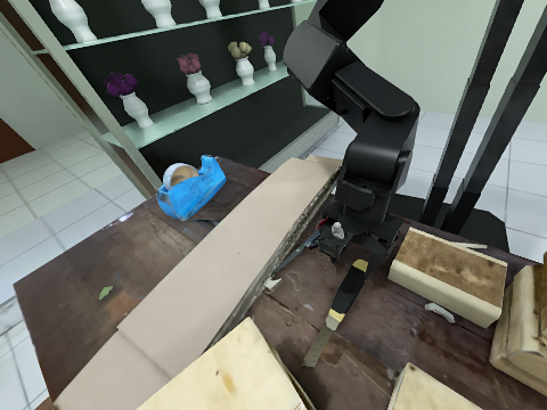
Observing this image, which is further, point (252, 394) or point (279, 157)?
point (279, 157)

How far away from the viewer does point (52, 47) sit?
2.752 ft

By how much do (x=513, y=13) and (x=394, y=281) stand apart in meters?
0.60

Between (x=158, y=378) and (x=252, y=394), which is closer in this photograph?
(x=252, y=394)

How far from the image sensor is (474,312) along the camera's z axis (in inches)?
10.62

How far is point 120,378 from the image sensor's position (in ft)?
1.17

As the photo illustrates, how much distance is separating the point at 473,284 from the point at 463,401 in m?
0.20

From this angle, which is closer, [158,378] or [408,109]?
[408,109]

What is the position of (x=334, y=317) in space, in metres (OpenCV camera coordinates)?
(0.105, 0.182, 0.342)

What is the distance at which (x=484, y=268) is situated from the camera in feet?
0.95

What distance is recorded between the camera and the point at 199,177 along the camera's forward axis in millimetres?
640

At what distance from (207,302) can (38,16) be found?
3.420 feet

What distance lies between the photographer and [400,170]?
0.22 meters

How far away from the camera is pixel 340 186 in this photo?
0.904 ft

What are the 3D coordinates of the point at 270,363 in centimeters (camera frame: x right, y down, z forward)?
(0.1, 14.7, 20.5)

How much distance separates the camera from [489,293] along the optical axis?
0.868 ft

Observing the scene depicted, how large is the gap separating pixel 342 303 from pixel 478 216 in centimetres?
108.1
